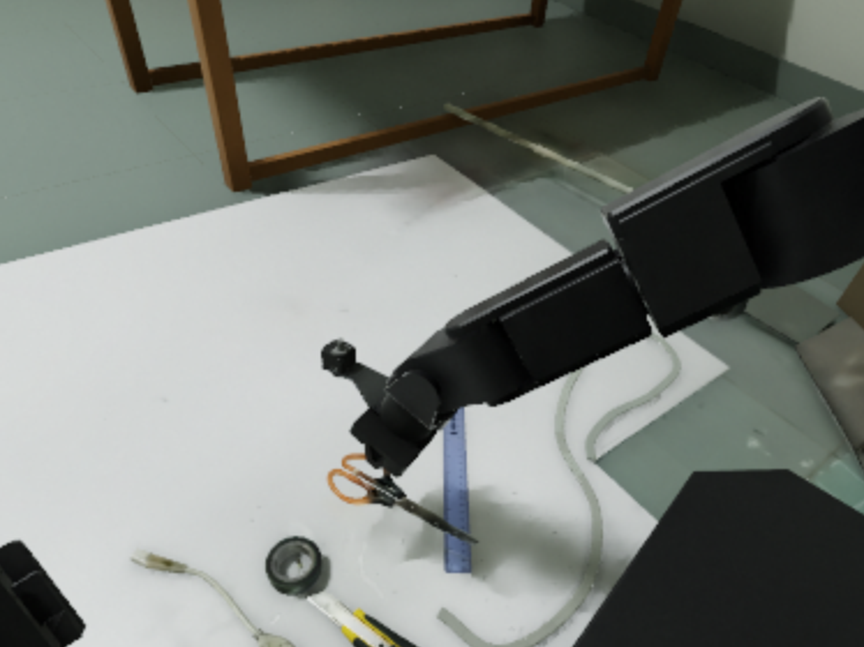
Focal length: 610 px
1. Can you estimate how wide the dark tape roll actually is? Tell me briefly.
About 0.060 m, judging by the image.
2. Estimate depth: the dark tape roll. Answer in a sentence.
Its depth is about 0.654 m.
